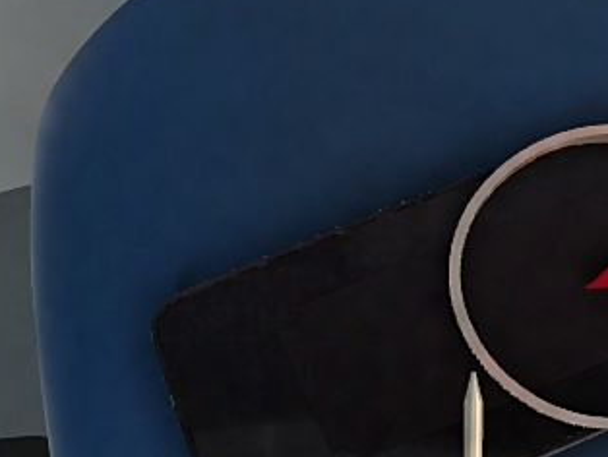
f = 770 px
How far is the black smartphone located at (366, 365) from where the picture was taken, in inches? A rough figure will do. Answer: Approximately 8 inches
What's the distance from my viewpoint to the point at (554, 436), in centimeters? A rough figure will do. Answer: Approximately 18 centimeters
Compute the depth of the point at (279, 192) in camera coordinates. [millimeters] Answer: Approximately 230 millimeters
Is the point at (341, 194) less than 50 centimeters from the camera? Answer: Yes
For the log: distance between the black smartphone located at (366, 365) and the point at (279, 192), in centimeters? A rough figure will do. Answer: Approximately 6 centimeters
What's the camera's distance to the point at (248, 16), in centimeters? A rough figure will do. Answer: Approximately 25 centimeters
